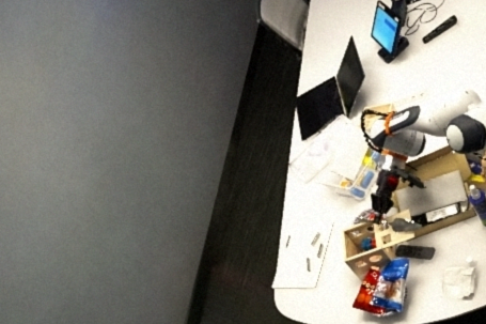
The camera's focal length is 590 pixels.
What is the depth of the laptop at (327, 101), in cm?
275.5
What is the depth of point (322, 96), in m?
2.824
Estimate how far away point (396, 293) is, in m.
1.898
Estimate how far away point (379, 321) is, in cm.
196.1
